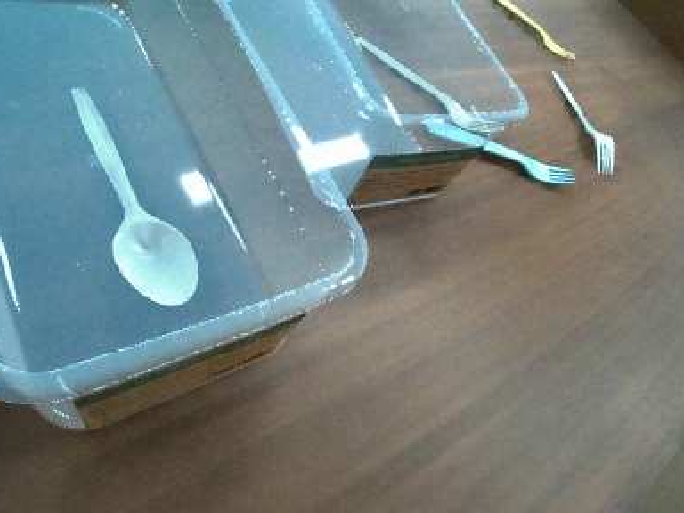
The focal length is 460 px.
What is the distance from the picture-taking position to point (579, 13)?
0.716m

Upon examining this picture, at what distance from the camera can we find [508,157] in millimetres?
416

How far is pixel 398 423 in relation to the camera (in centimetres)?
25.8

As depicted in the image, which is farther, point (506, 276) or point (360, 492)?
point (506, 276)

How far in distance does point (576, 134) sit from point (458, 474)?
412 mm

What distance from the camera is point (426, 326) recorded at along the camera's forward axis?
0.298 meters

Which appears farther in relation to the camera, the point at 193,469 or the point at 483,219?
the point at 483,219

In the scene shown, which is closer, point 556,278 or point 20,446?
point 20,446

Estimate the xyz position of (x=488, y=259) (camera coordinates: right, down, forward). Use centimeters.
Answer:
(11.5, 0.2, 35.1)

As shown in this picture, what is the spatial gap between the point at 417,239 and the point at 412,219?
0.018 m

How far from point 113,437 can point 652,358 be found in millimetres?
379

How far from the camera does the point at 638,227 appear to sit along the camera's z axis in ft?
1.471

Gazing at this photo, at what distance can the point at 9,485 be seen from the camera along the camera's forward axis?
193 mm

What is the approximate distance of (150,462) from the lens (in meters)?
0.212

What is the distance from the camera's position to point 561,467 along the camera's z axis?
27.6 centimetres

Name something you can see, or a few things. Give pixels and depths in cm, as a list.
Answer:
- white fork (606,157): 47.9 cm
- light blue fork (537,173): 42.9 cm
- cream yellow fork (545,40): 59.6 cm

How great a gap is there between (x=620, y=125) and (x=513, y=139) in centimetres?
21.1

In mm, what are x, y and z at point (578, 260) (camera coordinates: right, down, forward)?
(205, 4, 387)
